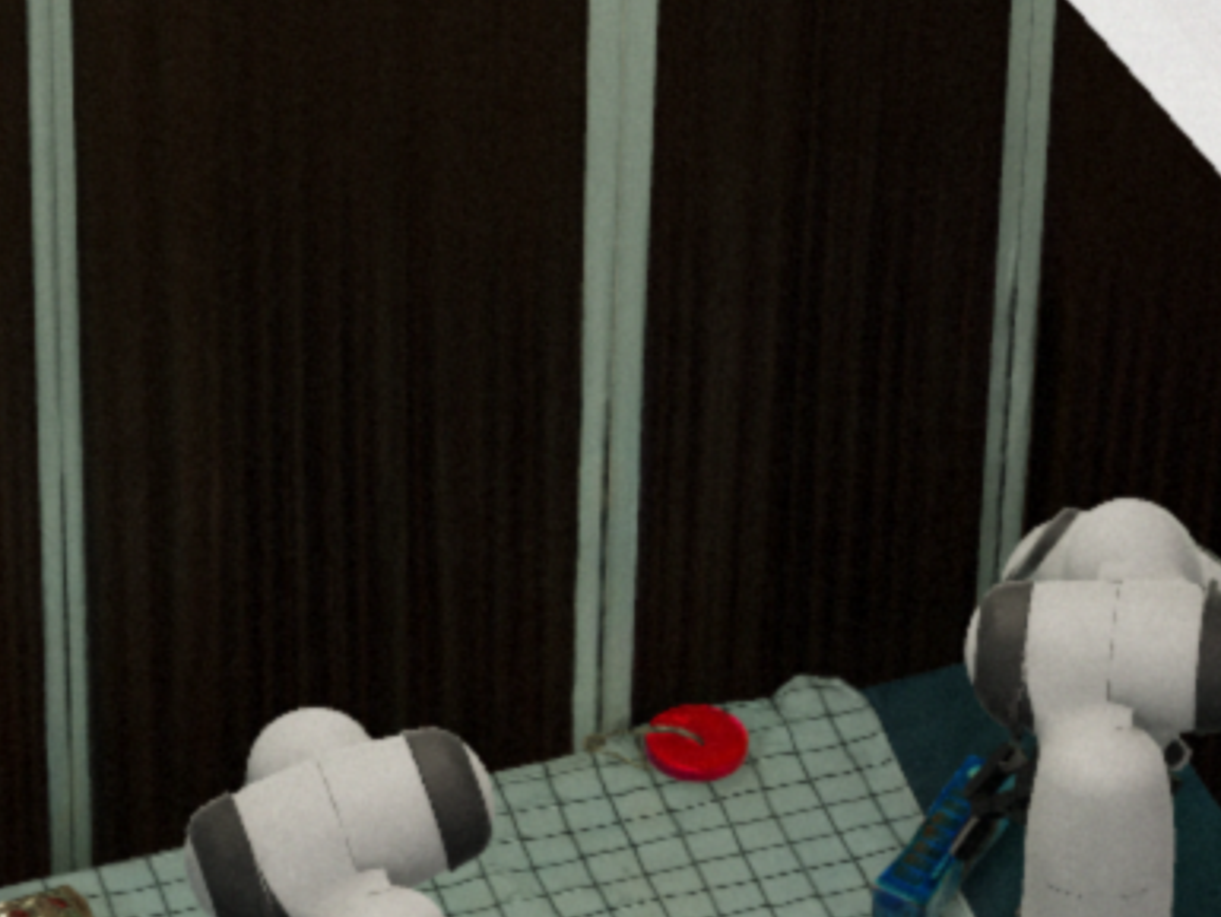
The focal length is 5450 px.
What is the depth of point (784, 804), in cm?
487.6
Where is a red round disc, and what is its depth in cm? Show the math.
Pixel: (708, 747)
Edge pixels: (584, 744), (748, 744)
Span in the image = 748 - 584 = 164 px
Real span: about 14.8 cm
Depth = focal length * real span / span in the image = 5450 * 14.8 / 164 = 491.8 cm
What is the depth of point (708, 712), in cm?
494.4
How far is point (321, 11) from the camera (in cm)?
444.6
